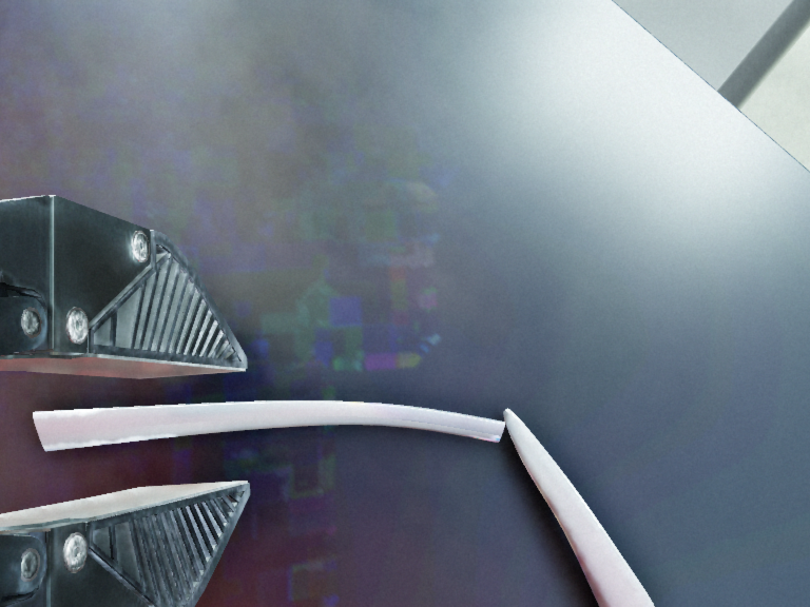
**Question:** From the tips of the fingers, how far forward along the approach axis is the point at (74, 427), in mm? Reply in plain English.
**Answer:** Along the tool axis, the point at (74, 427) sits beyond the tool tip by 7 mm.

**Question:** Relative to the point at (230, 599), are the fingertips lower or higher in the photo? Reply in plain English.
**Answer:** The fingertips are higher in the photo.

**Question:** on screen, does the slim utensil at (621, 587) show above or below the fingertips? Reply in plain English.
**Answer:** In the image, the slim utensil at (621, 587) is below the fingertips.

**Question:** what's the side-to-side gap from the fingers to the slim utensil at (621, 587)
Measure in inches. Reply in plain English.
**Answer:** The left/right displacement of the slim utensil at (621, 587) relative to the tool tip is 3.9 in to the right.

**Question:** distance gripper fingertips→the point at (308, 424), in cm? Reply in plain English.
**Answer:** Measured at the fingertips, my distance to the point at (308, 424) is 3.0 cm.

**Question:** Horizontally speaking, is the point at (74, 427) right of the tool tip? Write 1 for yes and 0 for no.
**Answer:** 0

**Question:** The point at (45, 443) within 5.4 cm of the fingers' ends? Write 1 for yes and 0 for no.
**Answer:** 1

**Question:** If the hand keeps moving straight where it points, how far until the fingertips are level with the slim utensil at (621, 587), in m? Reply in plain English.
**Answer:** The forward offset of the slim utensil at (621, 587) from the gripper's fingertips along the gripper's axis is 0.025 m.

